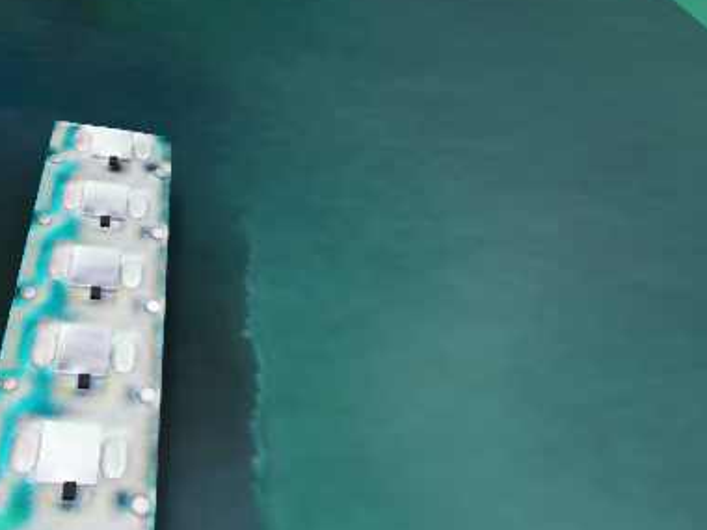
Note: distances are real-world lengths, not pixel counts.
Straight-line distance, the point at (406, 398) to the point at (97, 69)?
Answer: 19.8 cm
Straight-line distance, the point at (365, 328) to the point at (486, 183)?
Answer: 11.8 cm
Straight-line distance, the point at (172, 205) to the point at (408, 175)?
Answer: 11.1 cm
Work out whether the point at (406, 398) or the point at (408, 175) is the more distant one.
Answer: The point at (408, 175)
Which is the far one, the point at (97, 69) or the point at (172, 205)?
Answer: The point at (97, 69)
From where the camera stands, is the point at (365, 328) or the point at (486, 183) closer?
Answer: The point at (365, 328)
